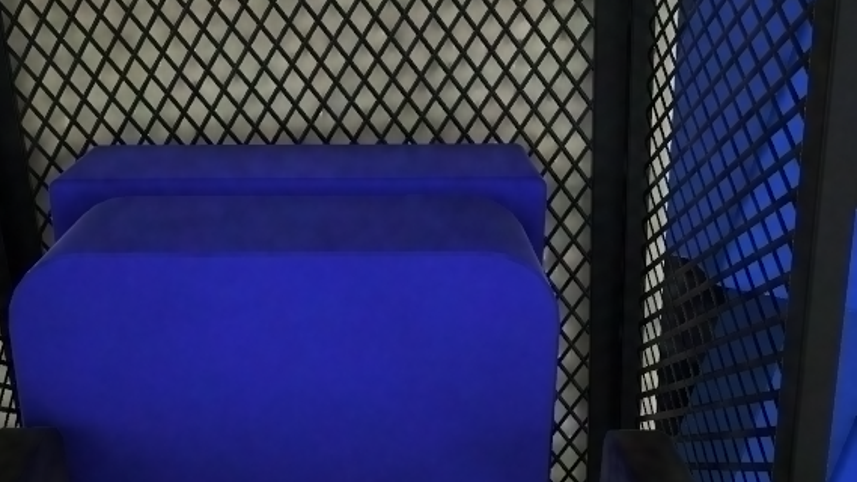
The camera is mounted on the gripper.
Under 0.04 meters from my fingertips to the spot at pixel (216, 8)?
No

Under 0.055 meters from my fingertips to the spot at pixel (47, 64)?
No

